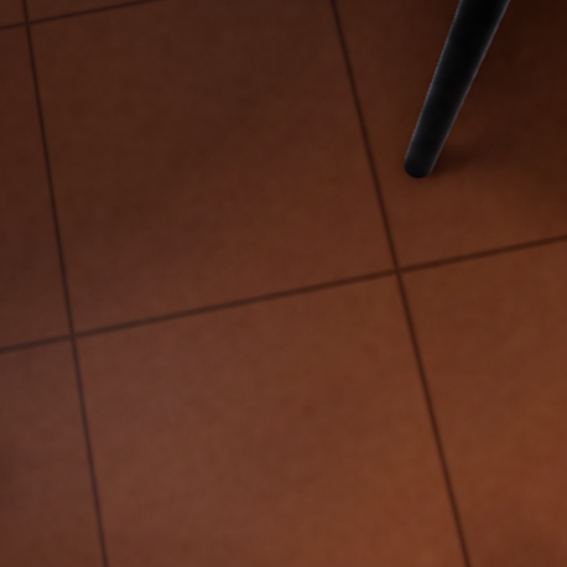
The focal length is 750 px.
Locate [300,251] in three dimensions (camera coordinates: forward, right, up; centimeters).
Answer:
(60.2, 1.3, 2.5)

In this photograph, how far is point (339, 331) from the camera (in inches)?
23.08

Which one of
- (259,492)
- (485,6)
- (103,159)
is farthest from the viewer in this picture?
(103,159)

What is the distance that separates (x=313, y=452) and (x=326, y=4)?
37.9cm

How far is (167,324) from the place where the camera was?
1.936ft

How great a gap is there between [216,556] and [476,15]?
404 mm

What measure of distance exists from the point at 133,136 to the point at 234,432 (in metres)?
0.258

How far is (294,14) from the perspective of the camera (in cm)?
65.1

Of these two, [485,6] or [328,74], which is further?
[328,74]

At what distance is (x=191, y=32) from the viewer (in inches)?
25.55

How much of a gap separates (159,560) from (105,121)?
0.354 metres

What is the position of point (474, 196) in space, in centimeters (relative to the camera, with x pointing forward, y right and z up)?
(61.0, 15.5, 7.1)

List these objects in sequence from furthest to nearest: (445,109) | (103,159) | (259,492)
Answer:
(103,159) → (259,492) → (445,109)

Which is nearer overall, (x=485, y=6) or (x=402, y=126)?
(x=485, y=6)

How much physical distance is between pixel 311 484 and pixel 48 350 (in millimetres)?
229

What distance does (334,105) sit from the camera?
24.83 inches

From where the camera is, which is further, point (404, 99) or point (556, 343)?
point (404, 99)

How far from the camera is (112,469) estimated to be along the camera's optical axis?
1.853 feet

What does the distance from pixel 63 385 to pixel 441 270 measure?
0.310 m

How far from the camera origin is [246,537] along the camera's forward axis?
1.809 ft

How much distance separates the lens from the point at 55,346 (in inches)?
23.14

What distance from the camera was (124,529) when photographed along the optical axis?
55.4cm

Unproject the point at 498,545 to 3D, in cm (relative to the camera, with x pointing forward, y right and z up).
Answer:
(54.7, 15.9, -19.3)
